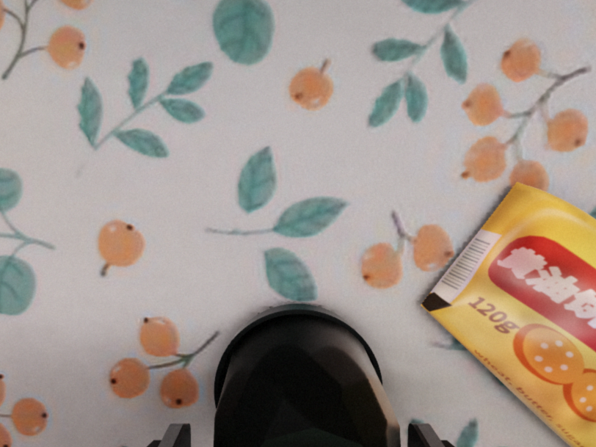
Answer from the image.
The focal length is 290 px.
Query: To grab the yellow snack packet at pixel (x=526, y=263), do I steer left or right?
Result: Right.
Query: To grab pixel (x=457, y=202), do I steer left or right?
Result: Right.
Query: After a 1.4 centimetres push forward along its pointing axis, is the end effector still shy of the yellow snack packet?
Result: Yes.
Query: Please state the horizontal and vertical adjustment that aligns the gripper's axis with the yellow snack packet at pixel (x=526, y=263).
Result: Right 11.1 centimetres, up 6.6 centimetres.
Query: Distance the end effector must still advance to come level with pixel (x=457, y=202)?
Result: 4.0 centimetres.
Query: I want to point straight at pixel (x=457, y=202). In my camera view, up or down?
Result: Up.
